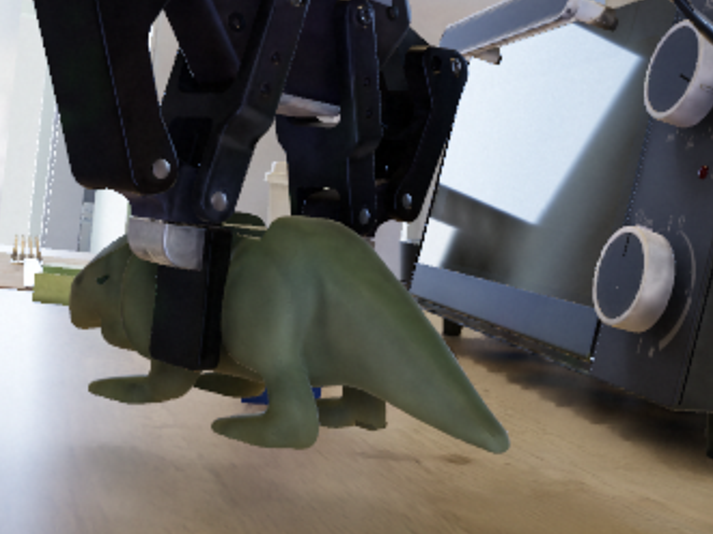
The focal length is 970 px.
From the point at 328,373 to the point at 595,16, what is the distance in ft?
1.01

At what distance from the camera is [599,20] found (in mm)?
482

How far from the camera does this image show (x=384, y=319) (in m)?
0.24

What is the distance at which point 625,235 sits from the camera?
0.39 meters

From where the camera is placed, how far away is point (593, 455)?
0.37 metres

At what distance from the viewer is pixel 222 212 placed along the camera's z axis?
25.1 cm

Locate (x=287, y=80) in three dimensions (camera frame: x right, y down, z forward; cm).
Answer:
(-1.8, -5.0, 26.4)

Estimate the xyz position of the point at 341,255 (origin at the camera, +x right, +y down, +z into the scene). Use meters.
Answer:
(-0.003, -0.003, 0.249)

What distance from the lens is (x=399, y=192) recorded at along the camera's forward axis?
0.30 meters

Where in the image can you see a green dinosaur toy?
(296, 321)

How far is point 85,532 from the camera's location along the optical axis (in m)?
0.24

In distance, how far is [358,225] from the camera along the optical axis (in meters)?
0.29
